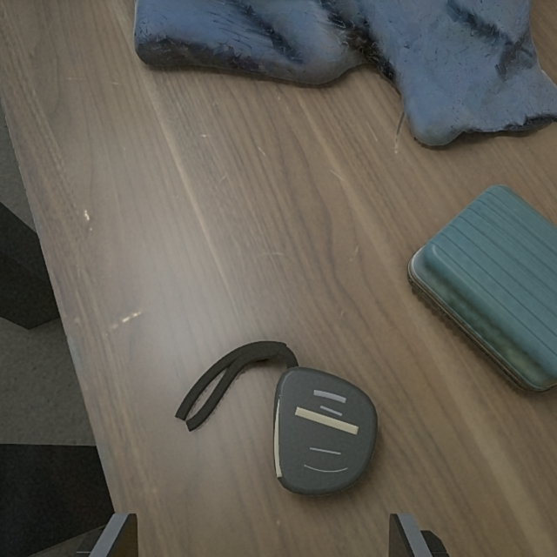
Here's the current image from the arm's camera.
In the tool frame, the up-or-down offset from the tool line to the teal ribbed case at <509, 372> is 19 mm up.
To face the dark grey rounded case at <325, 406> head-on, the hand should translate 31 mm to the right and 5 mm up.
Your fingertips get to pixel <419, 298> if you move the hand 99 mm to the right, 58 mm up and 163 mm forward.
For alignment with the teal ribbed case at <509, 372>, the direction of travel is right.
To line up with pixel <536, 473>, the gripper must shift right.
